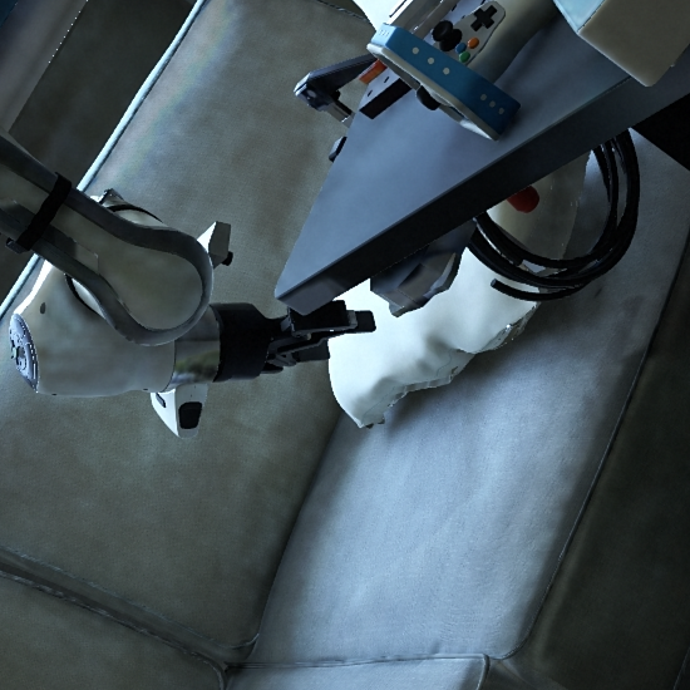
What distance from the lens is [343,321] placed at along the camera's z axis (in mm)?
1328

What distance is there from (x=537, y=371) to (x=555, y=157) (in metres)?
0.639

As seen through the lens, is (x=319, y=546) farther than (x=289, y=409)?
No

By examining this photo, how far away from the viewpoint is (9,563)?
1.744 metres

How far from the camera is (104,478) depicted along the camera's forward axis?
1.722 m

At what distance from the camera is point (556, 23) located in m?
0.812

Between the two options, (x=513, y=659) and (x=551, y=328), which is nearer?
(x=513, y=659)

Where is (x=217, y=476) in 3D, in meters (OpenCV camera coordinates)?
(-0.158, 0.162, 1.744)

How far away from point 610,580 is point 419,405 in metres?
0.444

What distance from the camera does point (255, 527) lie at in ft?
5.708

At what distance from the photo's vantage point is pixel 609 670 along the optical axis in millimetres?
1163

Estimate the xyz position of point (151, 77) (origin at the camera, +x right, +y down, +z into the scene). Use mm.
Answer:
(-275, -379, 2002)

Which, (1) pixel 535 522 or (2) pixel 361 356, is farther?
(2) pixel 361 356

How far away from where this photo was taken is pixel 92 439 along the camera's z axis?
1738mm

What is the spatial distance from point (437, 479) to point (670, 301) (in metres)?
0.308

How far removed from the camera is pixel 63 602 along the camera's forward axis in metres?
1.729

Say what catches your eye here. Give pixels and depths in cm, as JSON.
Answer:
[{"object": "white controller", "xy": [496, 30], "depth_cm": 81.0}]

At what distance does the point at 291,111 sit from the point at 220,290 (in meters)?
0.289
